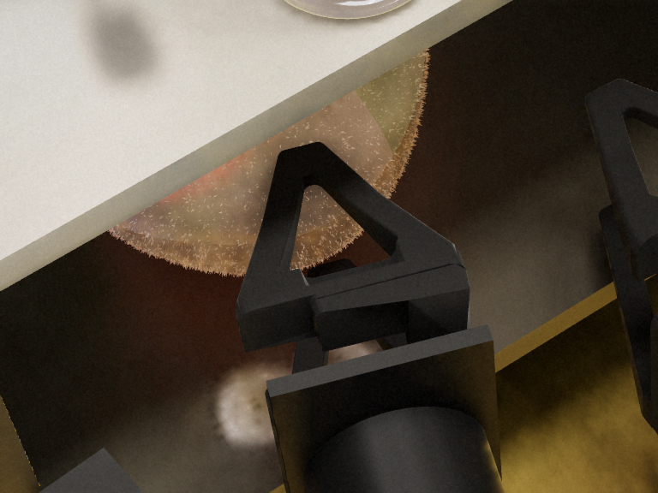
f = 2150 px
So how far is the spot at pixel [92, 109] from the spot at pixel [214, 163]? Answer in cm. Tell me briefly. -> ~3.6 cm
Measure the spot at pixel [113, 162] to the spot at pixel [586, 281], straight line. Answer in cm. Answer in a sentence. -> My estimate is 24.6 cm.
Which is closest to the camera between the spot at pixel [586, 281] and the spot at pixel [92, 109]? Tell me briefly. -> the spot at pixel [92, 109]
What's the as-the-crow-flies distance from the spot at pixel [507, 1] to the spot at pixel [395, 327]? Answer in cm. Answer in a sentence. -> My estimate is 10.0 cm.
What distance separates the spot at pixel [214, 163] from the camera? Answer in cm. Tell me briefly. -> Around 58.7 cm.
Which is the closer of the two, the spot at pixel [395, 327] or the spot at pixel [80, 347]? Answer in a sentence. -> The nearer one is the spot at pixel [395, 327].
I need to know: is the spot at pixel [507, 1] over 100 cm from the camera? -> Nope
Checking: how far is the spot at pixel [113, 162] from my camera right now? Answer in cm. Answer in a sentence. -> Its depth is about 57.6 cm.
